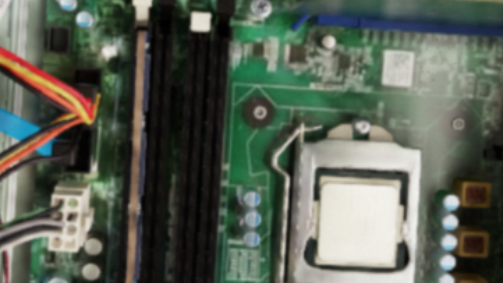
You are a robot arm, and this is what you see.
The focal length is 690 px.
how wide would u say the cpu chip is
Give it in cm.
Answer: around 3.2 cm
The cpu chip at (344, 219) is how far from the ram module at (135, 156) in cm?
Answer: around 14.9 cm
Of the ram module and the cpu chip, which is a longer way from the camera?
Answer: the cpu chip
